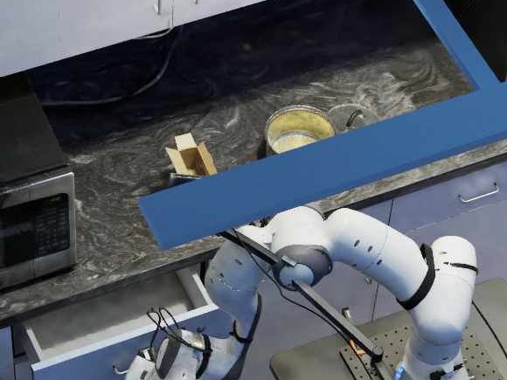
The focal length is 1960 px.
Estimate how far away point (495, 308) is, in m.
4.47
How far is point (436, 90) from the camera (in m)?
4.87
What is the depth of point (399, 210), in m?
4.76
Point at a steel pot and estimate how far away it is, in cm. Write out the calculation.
Position in the image: (282, 120)
Opposite edges: (264, 135), (328, 115)
Size in the image = sqrt((328 - 264)^2 + (135 - 115)^2) = 67 px
Physical size ≈ 16.7 cm
Depth = focal length * physical size / size in the image = 1960 * 16.7 / 67 = 488.5 cm
